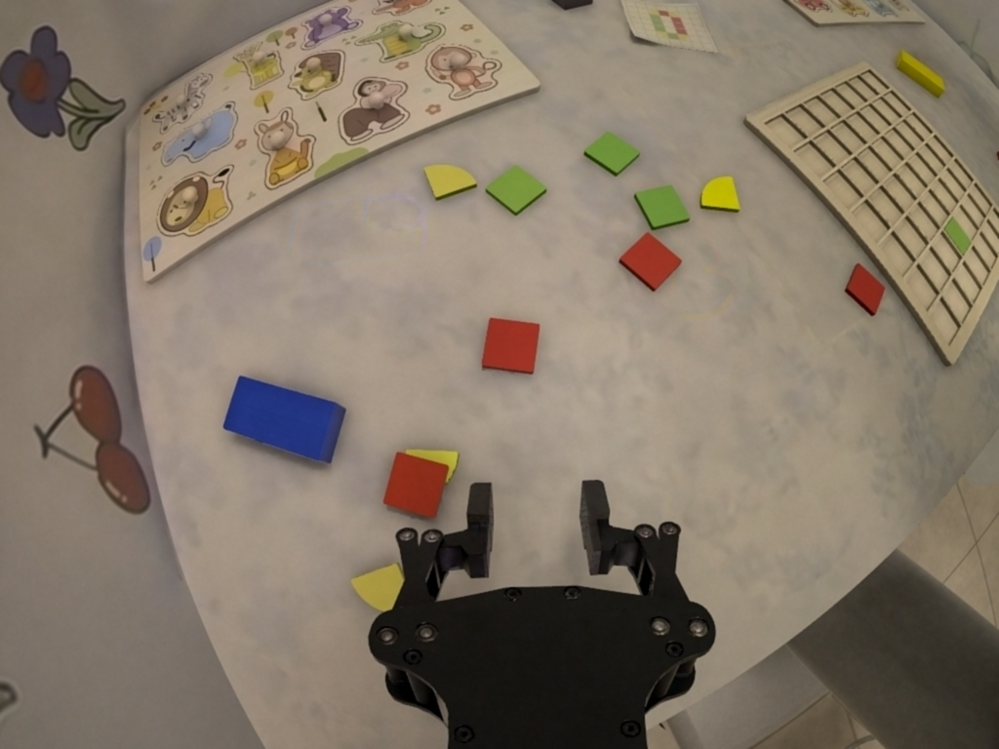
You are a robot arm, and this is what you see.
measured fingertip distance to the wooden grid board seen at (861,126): 392 millimetres.
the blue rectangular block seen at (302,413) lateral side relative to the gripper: Left.
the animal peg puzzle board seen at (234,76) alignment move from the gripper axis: Left: 248 millimetres, up: 215 millimetres.
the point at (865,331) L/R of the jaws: Right.
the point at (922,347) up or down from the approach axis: Up.
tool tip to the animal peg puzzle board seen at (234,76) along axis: 250 millimetres.
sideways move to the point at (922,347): Right: 261 millimetres.
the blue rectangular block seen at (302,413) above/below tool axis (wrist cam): Up: 6 millimetres.
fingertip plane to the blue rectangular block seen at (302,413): 53 millimetres.
